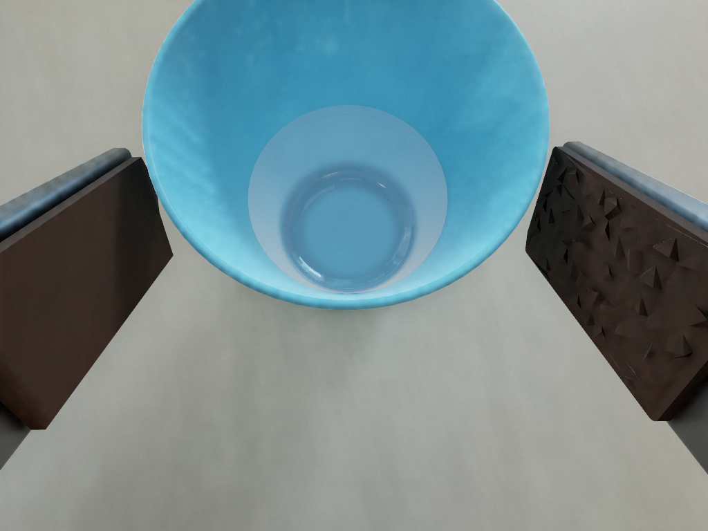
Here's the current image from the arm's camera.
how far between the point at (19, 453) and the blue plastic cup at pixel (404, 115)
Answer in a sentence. The segment joining the point at (19, 453) and the blue plastic cup at pixel (404, 115) has a length of 17.7 centimeters.
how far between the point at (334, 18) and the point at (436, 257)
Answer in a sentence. The segment joining the point at (334, 18) and the point at (436, 257) has a length of 6.3 centimeters.
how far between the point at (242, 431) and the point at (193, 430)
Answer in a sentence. The segment joining the point at (242, 431) and the point at (193, 430) has a length of 1.8 centimeters.
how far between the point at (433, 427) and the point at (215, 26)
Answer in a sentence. The segment joining the point at (433, 427) and the point at (215, 26) has a length of 13.7 centimeters.
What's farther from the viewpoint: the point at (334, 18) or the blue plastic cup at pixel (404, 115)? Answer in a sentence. Measured from the camera, the farther of the point at (334, 18) and the blue plastic cup at pixel (404, 115) is the blue plastic cup at pixel (404, 115).
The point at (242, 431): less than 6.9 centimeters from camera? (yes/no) No
